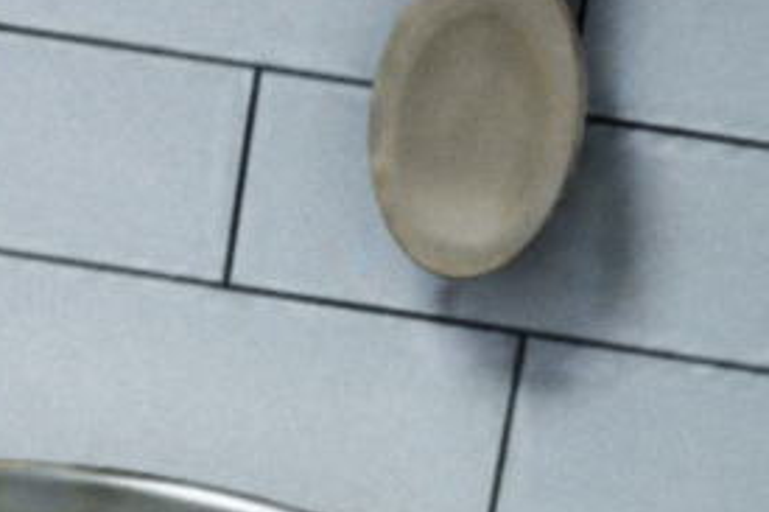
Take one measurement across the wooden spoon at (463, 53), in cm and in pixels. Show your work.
Physical size: about 3.2 cm
Endpoints: (383, 53), (581, 53)
Size in pixels = 581 - 383 = 198 px
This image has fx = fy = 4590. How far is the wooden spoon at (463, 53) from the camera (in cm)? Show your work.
Distance from the camera = focal length * physical size / size in pixels = 4590 * 3.2 / 198 = 74.2 cm
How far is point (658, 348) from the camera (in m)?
0.76
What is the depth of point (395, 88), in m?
0.73
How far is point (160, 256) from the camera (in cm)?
76.1
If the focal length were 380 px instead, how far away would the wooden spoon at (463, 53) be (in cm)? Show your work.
Distance from the camera = focal length * physical size / size in pixels = 380 * 3.2 / 198 = 6.1 cm
